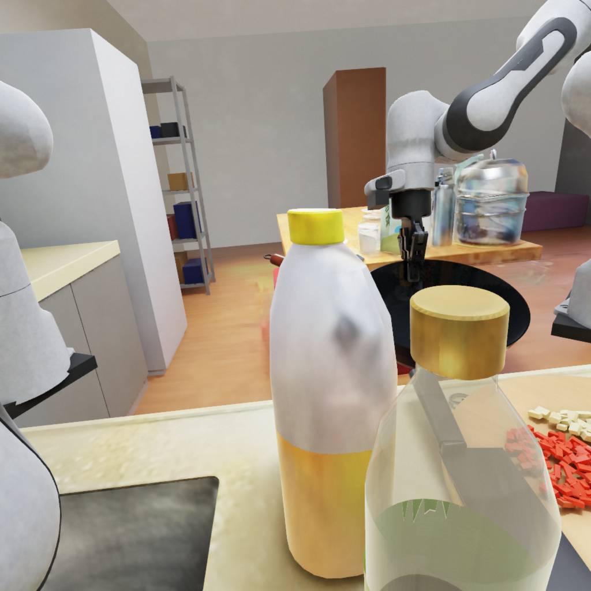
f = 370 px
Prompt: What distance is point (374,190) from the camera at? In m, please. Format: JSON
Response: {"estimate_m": 0.694}

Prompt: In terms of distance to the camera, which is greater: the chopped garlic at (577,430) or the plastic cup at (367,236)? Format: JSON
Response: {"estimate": "plastic cup"}

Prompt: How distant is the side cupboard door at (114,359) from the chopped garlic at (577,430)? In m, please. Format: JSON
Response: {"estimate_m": 1.678}

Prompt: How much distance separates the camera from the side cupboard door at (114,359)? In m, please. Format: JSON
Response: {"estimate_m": 1.632}

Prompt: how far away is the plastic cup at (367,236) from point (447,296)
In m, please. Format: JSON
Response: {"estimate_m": 1.324}

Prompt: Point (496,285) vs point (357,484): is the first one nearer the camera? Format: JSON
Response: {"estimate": false}

